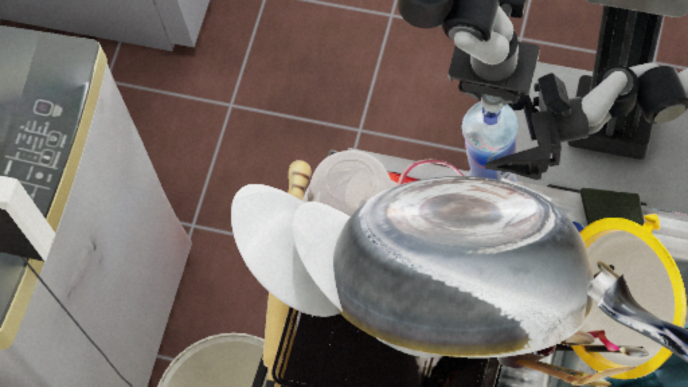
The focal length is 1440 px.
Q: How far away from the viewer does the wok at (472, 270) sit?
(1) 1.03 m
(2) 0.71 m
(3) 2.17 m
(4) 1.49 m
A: 4
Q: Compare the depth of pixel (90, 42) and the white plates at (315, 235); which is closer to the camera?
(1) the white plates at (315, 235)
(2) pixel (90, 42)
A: 1
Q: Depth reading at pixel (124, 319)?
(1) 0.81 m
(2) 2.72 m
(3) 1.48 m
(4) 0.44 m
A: 2
